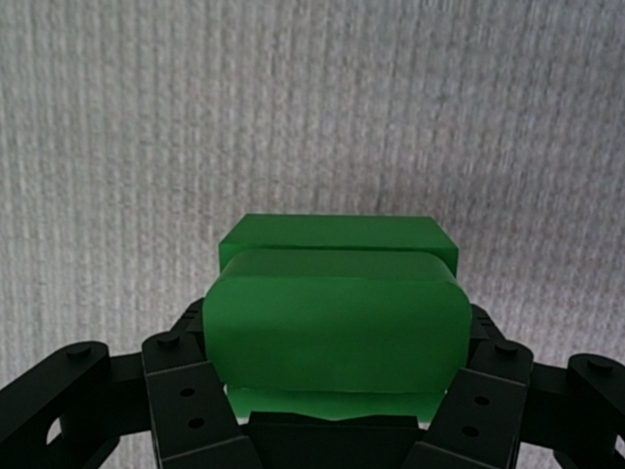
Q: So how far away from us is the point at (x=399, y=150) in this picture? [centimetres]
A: It's about 22.5 cm away.
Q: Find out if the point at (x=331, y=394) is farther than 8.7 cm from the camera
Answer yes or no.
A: yes
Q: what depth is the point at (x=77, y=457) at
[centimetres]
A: I'd say 10.0 cm.
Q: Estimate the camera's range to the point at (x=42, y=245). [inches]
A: 9.8 in or so.
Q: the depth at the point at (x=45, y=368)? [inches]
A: I'd estimate 3.9 in.
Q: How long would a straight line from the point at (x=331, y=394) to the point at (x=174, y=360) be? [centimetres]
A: ~5.0 cm
